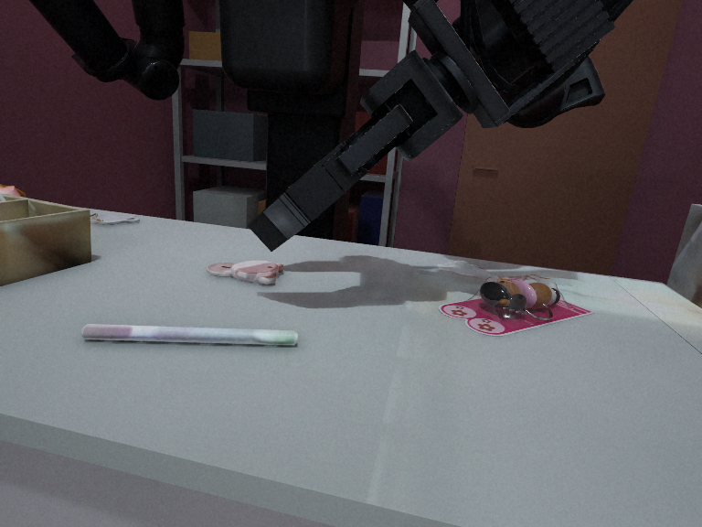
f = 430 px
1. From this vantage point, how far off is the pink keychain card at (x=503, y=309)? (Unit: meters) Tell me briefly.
Estimated at 0.33 metres.
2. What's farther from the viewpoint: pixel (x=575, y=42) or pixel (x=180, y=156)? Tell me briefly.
Pixel (x=180, y=156) is more distant.
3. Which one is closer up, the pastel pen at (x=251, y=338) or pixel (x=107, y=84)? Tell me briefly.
The pastel pen at (x=251, y=338) is closest.
